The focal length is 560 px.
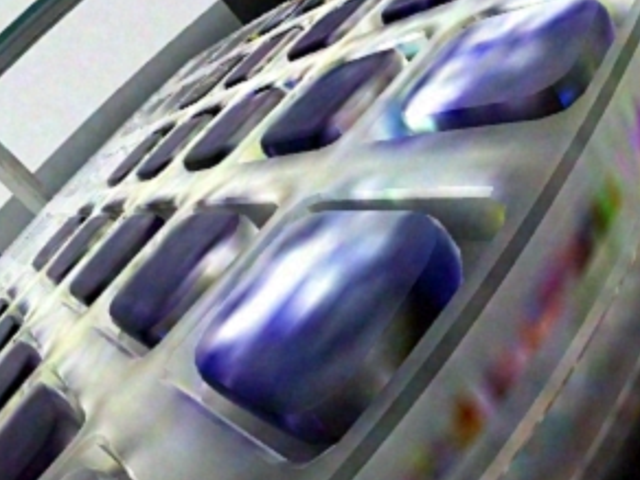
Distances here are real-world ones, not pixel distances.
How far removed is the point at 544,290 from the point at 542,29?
5.9cm

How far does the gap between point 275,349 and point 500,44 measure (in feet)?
0.253

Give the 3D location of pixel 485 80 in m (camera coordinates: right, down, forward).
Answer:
(0.032, -0.031, 0.102)

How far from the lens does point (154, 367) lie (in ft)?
0.345

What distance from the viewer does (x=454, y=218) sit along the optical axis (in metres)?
0.090

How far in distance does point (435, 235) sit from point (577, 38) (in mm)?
49

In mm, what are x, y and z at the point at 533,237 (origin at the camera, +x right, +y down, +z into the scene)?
(28, 0, 70)

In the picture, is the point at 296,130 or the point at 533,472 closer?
the point at 533,472

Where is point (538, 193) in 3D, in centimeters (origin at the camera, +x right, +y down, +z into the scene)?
(3.0, -0.6, 7.2)

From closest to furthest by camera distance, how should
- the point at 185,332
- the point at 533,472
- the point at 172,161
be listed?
1. the point at 533,472
2. the point at 185,332
3. the point at 172,161

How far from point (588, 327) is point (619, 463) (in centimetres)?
2.2

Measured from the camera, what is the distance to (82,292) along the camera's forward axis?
0.173 m

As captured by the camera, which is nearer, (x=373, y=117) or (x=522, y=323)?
(x=522, y=323)

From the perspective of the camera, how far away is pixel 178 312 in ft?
0.387

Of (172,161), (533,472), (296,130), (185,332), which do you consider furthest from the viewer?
(172,161)

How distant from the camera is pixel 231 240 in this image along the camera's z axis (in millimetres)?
126

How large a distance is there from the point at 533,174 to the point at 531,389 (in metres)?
0.030

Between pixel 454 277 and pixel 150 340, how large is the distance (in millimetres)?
73

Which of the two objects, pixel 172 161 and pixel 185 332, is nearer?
pixel 185 332

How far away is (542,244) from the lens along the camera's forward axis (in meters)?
0.071

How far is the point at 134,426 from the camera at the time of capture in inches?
3.67

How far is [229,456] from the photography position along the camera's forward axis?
72mm

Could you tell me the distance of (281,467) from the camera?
6.5cm
